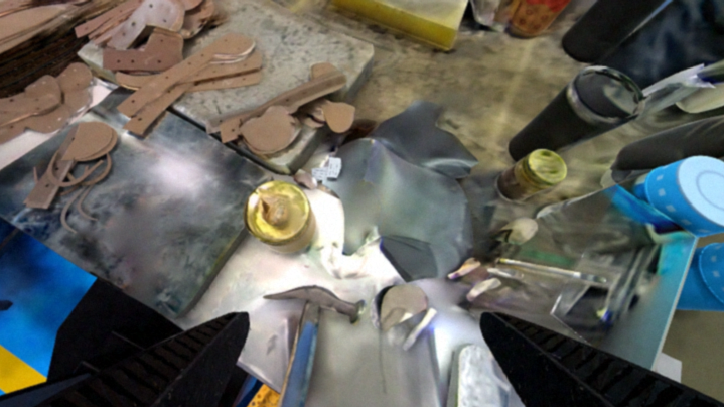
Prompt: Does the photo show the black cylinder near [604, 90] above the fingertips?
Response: Yes.

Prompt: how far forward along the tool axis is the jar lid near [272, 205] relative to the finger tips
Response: 183 mm.

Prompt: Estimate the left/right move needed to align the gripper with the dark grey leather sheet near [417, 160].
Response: 112 mm right.

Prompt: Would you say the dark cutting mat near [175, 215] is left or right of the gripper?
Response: Left.

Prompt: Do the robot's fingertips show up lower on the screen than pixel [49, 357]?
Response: No.

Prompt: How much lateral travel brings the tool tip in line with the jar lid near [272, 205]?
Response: 98 mm left.

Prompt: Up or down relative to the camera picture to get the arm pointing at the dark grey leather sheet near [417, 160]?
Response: Up.

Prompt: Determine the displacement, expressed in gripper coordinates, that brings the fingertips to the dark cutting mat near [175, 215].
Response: 256 mm left, 27 mm down, 232 mm forward.

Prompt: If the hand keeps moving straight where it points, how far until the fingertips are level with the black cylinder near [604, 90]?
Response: 252 mm.

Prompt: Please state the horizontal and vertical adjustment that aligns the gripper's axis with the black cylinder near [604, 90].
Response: 340 mm right, 142 mm up.

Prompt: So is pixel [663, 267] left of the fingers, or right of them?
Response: Right.

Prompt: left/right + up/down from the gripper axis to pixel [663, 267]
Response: 332 mm right, 56 mm down.

